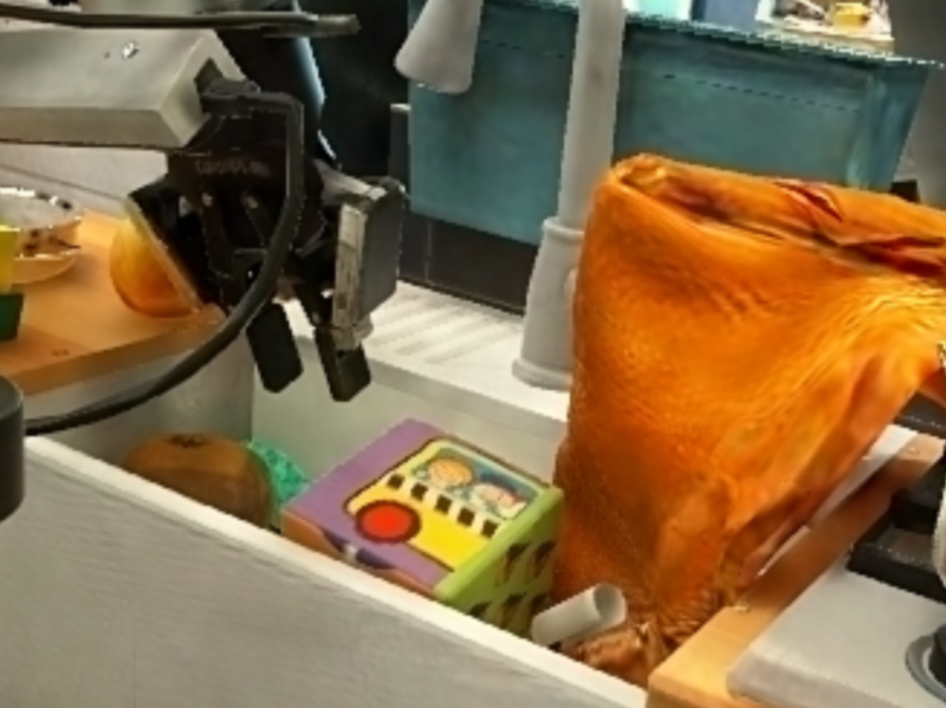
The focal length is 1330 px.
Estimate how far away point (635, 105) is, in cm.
62.8
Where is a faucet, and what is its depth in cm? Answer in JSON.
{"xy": [449, 21], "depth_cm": 62.8}
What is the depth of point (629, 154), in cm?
63.7
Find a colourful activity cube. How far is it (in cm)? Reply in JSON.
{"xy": [484, 515], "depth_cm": 49.0}
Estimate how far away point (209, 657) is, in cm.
50.5
